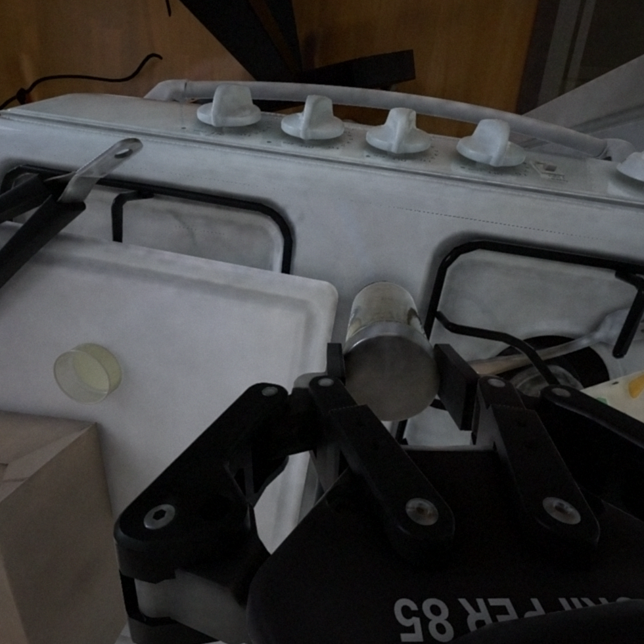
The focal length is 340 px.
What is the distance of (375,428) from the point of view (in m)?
0.087

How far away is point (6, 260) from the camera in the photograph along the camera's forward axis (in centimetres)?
20.9

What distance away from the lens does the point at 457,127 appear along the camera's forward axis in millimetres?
973

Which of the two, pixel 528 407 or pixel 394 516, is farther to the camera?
pixel 528 407

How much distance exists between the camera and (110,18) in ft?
3.245

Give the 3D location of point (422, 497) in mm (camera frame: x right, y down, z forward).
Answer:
(19, 33, 67)

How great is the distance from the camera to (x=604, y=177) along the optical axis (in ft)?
0.816

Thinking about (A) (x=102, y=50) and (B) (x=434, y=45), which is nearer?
(B) (x=434, y=45)

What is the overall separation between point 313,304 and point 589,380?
0.298 m

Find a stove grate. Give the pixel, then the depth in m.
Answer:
(120, 200), 0.222 m

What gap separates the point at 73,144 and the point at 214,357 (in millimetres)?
184

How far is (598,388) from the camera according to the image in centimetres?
20.1

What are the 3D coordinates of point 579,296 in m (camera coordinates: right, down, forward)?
(0.195, -0.021, 0.251)

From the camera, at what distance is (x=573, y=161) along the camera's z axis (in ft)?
0.891

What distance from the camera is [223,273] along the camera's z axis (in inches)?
8.33

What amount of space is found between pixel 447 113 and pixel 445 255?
0.199 metres

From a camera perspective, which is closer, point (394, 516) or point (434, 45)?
point (394, 516)

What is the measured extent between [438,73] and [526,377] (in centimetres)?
104.2
